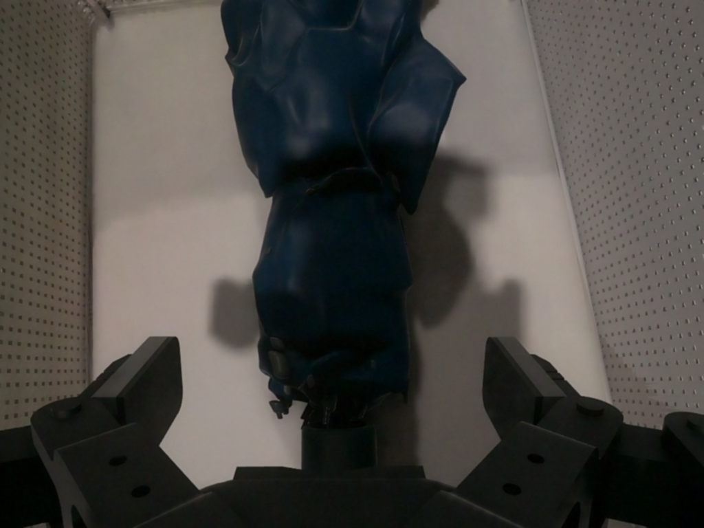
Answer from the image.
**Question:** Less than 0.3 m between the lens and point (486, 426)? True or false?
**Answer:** True

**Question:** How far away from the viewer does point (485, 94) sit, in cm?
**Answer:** Roughly 29.9 cm from the viewpoint.

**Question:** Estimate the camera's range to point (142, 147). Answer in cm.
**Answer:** Depth: 28.5 cm.

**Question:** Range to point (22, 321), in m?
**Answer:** 0.212 m or so.

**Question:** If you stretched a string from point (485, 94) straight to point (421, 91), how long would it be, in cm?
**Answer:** Close to 9.1 cm.

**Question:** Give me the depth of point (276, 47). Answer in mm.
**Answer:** Depth: 224 mm.

